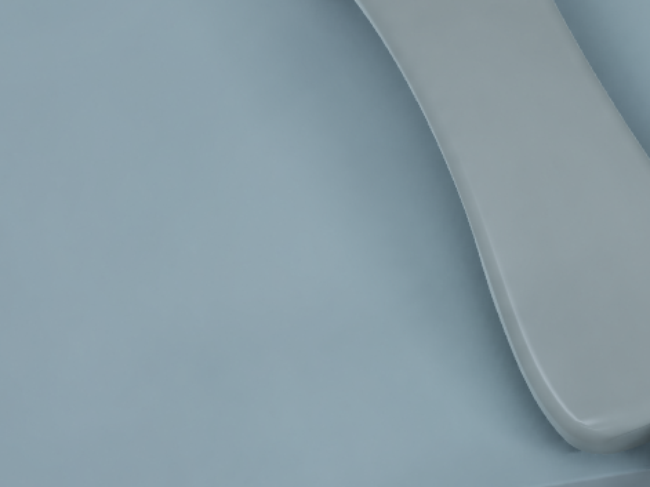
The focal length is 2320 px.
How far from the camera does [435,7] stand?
1.905 feet

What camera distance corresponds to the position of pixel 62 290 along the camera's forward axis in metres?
0.604

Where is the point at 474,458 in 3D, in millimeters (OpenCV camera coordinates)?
(37, 53, 577)

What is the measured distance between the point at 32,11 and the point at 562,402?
0.187 meters

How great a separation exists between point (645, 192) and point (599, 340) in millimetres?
39

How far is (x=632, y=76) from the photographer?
0.613 meters

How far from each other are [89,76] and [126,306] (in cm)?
6.8

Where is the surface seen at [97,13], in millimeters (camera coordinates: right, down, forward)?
(-62, -63, 635)

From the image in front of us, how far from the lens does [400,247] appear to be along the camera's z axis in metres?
0.600

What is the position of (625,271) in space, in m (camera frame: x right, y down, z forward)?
(0.073, 0.007, 0.565)

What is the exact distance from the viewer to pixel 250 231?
60.6 centimetres

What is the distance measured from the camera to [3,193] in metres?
0.616

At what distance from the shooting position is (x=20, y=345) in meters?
0.600

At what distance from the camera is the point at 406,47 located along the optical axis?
57.9cm

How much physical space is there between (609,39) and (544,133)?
0.193ft

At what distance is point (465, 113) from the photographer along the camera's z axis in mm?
572
